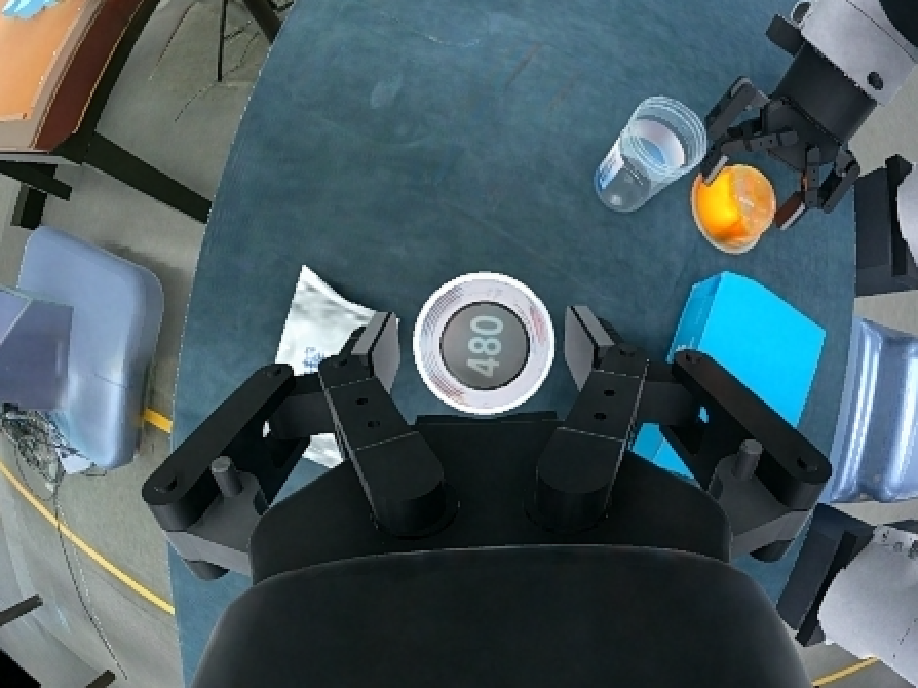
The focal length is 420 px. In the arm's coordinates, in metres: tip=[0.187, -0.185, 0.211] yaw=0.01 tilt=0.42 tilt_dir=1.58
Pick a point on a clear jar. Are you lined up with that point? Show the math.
Clear jar: pixel (656, 124)
Where the gripper would land: (479, 332)
Error right in the picture ≈ 0.141 m
Error up in the picture ≈ 0.150 m
Picture right, in the arm's axes = (cos(yaw), sin(yaw)) = (cos(0.01), sin(0.01)) = (1.000, 0.010)
Picture up, in the arm's axes = (-sin(yaw), cos(yaw)) = (-0.010, 1.000)
Move = error right · picture right + error up · picture up = 0.141 · (1.000, 0.010) + 0.150 · (-0.010, 1.000) = (0.139, 0.151) m
Goal = tip + move = (0.187, -0.185) + (0.139, 0.151) = (0.326, -0.034) m
Length of the move = √(0.139² + 0.151²) = 0.205 m
Lined up (within 0.02 m)? 0.205 ≥ 0.02, so no
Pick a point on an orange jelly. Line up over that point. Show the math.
Orange jelly: pixel (717, 210)
Where the gripper would land: (479, 332)
Error right in the picture ≈ 0.218 m
Error up in the picture ≈ 0.097 m
Picture right, in the arm's axes = (cos(yaw), sin(yaw)) = (cos(0.01), sin(0.01)) = (1.000, 0.010)
Picture up, in the arm's axes = (-sin(yaw), cos(yaw)) = (-0.010, 1.000)
Move = error right · picture right + error up · picture up = 0.218 · (1.000, 0.010) + 0.097 · (-0.010, 1.000) = (0.217, 0.099) m
Goal = tip + move = (0.187, -0.185) + (0.217, 0.099) = (0.404, -0.086) m
Length of the move = √(0.217² + 0.099²) = 0.239 m
Lined up before the move (within 0.02 m)? 0.239 ≥ 0.02, so no
